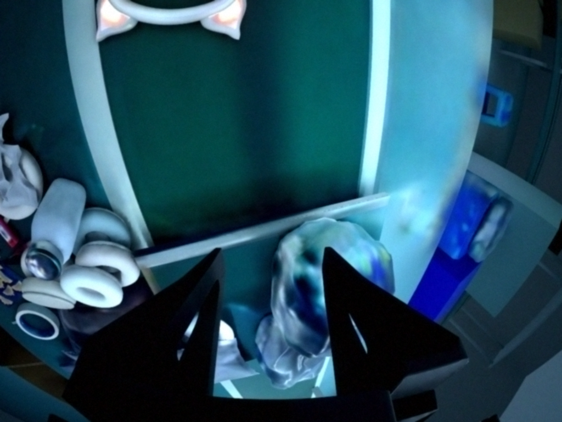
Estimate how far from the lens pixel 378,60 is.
approximately 0.34 metres
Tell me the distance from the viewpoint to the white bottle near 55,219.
approximately 0.18 metres
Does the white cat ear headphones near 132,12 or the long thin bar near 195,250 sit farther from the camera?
the long thin bar
